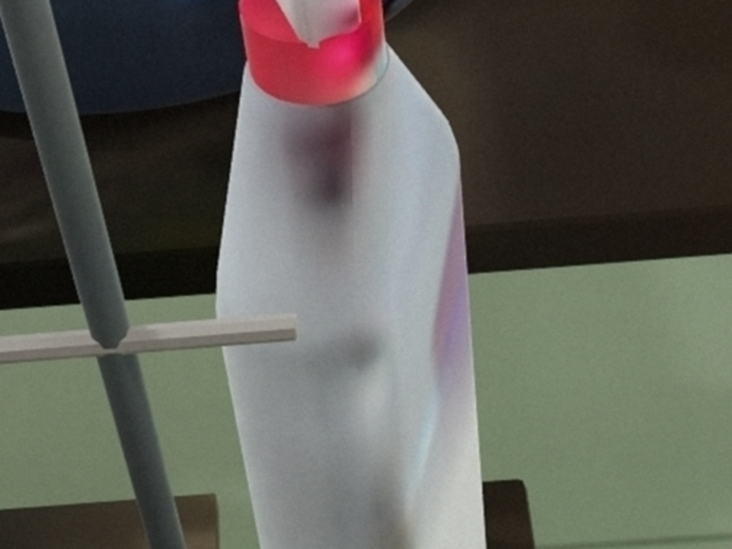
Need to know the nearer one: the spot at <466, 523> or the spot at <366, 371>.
the spot at <366, 371>
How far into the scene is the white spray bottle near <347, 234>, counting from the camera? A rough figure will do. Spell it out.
forty-one centimetres
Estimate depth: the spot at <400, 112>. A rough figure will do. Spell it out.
forty-two centimetres
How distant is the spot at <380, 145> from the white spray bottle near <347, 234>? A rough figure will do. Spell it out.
two centimetres
